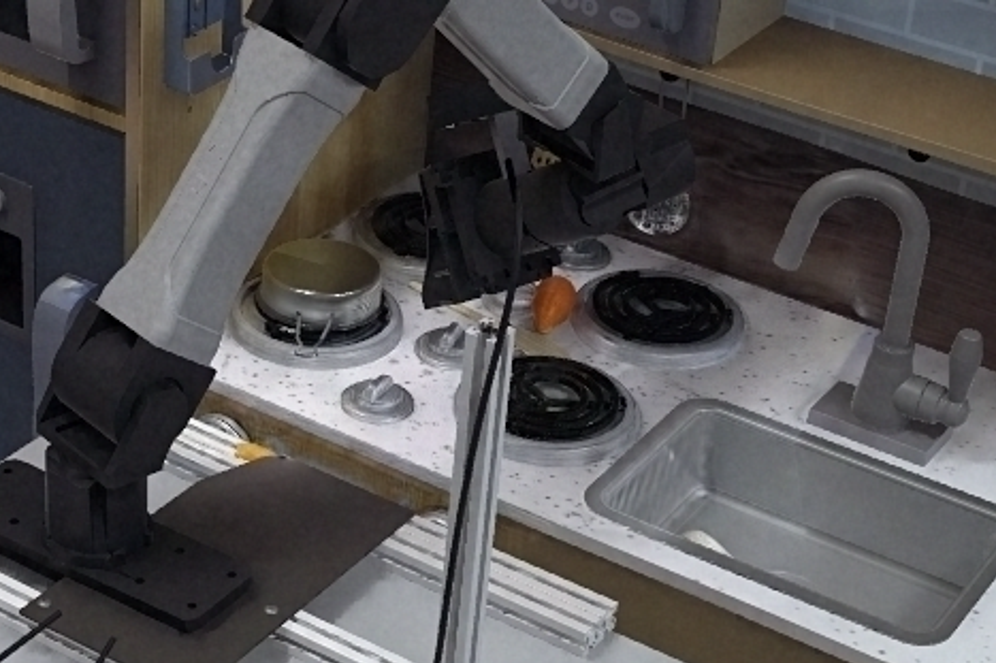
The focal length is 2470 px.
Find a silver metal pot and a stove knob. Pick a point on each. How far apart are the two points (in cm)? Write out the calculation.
Silver metal pot: pixel (318, 288), depth ≈ 181.5 cm
Stove knob: pixel (389, 399), depth ≈ 176.3 cm
Offset across the image ≈ 9.6 cm
Depth offset = 181.5 − 176.3 = 5.2 cm
Total distance = √(offset across the image² + depth offset²) = √(9.6² + 5.2²) = 10.9 cm
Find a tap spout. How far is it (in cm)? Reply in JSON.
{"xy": [834, 184], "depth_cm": 169.3}
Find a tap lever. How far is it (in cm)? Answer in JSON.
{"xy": [962, 346], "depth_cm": 171.1}
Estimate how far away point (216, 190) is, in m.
1.459
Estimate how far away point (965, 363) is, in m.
1.715
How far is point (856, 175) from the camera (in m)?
1.689
